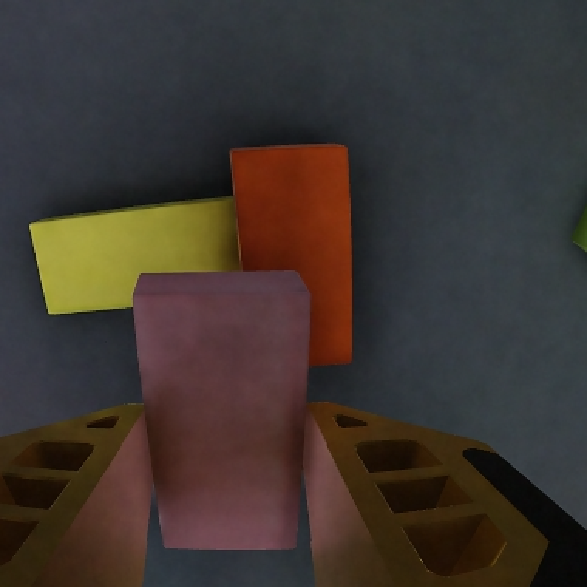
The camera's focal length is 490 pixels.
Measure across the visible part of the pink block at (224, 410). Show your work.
Real span ~ 3.0 cm
Edge pixels: (144, 410), (305, 410)
Span in pixels = 305 - 144 = 161 px
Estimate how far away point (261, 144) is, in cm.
14.2
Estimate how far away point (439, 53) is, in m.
0.131
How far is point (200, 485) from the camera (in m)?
0.094
